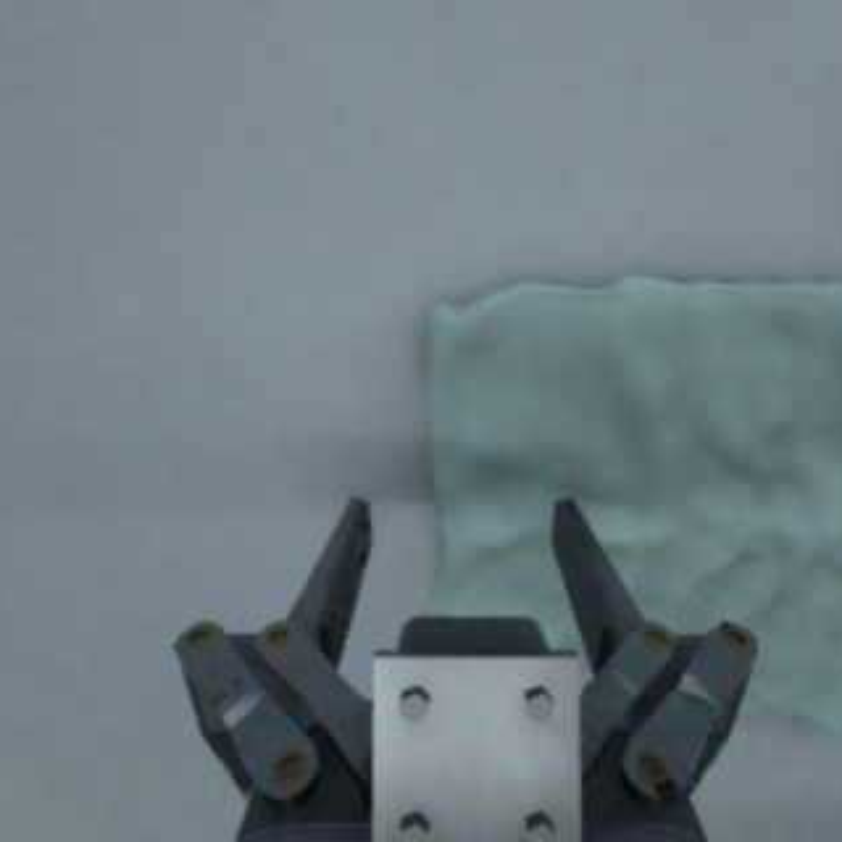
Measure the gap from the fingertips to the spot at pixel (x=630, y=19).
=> About 181 millimeters.
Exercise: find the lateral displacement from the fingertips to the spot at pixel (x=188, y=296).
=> Left by 108 millimeters.
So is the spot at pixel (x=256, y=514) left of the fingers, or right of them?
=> Left.
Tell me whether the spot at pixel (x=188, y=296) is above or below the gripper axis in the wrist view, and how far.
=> Up by 85 millimeters.
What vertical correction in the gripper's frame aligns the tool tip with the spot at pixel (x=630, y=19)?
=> Up by 172 millimeters.
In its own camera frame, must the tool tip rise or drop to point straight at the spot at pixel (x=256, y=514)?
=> Down.
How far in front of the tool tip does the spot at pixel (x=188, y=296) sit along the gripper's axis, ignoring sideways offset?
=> About 17 millimeters.
